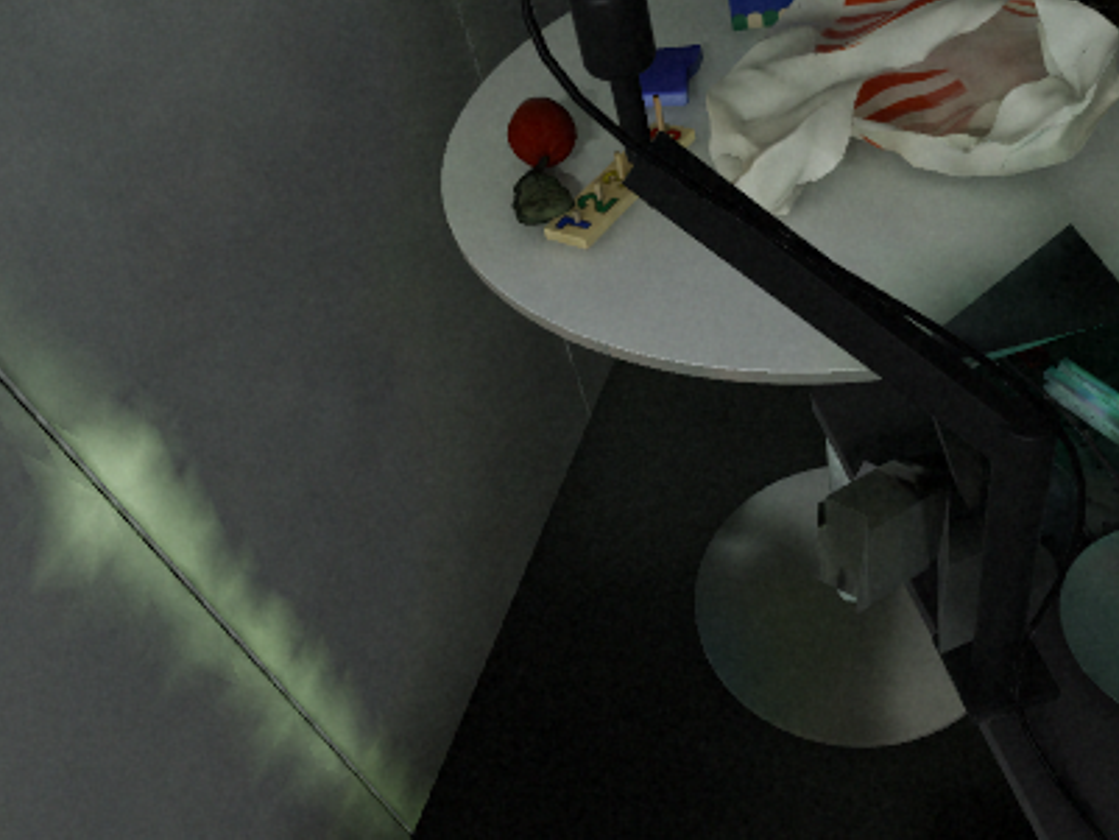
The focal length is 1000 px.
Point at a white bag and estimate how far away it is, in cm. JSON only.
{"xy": [992, 46], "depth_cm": 116.1}
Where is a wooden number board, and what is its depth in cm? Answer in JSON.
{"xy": [587, 224], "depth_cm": 102.3}
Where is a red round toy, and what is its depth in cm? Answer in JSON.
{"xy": [542, 132], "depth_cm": 108.6}
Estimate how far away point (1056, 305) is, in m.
0.760
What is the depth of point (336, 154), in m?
1.377
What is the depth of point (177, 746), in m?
1.180
